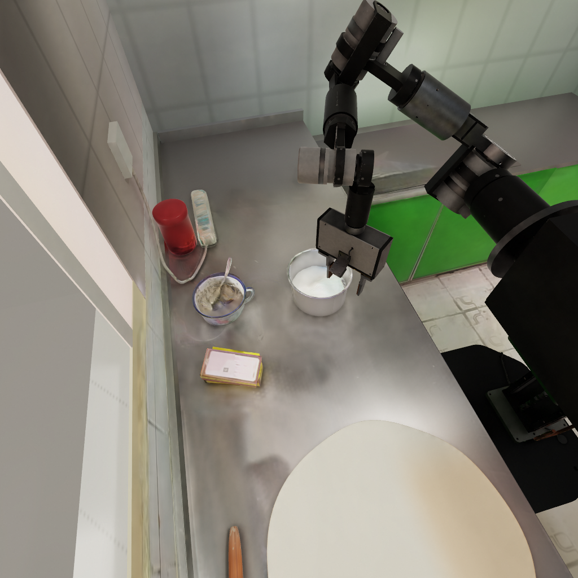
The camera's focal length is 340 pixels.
width of the red plastic jar (inches): 3.3
width across the small box near 242,363 (inches): 2.8
the red plastic jar measured length (inches): 6.2
the small box near 242,363–the red plastic jar near 180,235 distance (inches): 16.6
distance from the enamel mug near 235,294 to the long brown wooden rolling pin near 235,545 (inches): 20.2
